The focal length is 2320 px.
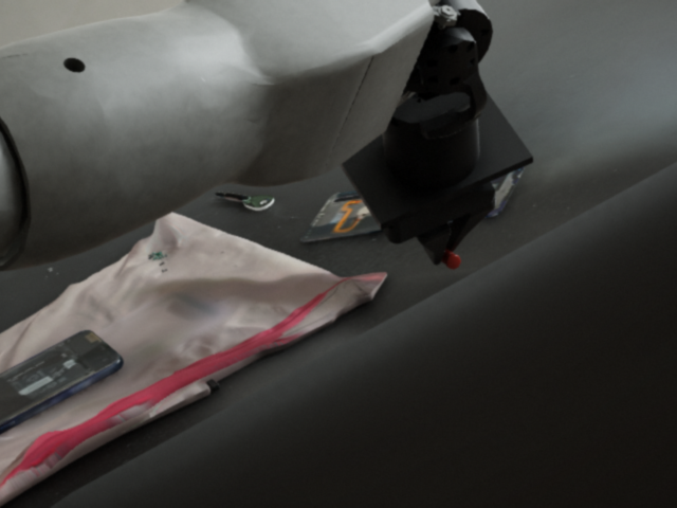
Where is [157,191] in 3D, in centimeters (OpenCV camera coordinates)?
(-8.7, -3.0, 111.3)

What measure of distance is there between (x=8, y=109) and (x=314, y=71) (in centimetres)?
17.5

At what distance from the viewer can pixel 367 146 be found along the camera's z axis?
1400 mm

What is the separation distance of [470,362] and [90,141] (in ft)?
0.816

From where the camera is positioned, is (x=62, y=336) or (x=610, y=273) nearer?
(x=610, y=273)

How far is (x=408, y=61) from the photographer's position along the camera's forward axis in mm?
1235

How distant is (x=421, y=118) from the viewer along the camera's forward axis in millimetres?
1324

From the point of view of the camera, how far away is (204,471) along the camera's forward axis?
2.905 feet

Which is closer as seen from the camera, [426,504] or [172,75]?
[426,504]

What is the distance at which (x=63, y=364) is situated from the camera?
1.589 metres

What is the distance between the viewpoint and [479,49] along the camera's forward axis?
50.94 inches

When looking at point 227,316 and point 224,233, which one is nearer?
point 227,316

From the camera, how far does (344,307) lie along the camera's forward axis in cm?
153.9

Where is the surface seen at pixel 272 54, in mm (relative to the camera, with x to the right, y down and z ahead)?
(-33, -100, 1161)

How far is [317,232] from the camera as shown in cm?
166.9

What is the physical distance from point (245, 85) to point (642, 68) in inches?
25.75

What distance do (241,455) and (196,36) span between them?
31.5 centimetres
